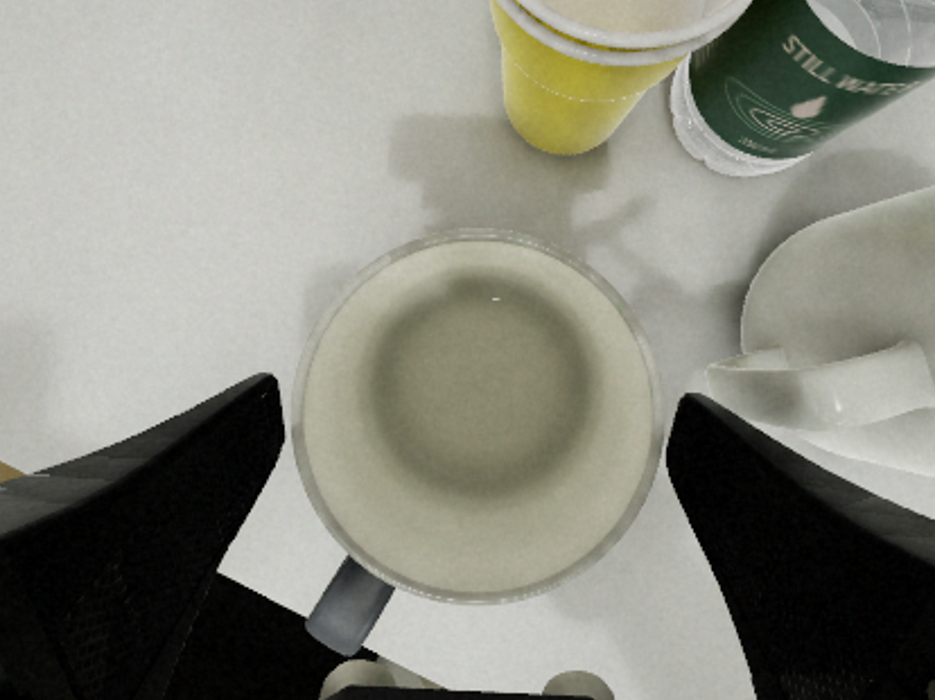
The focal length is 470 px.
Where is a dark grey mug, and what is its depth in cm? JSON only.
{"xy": [464, 396], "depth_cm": 18.1}
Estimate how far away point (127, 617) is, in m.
0.070
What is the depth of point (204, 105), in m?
0.191
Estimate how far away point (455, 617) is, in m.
0.182
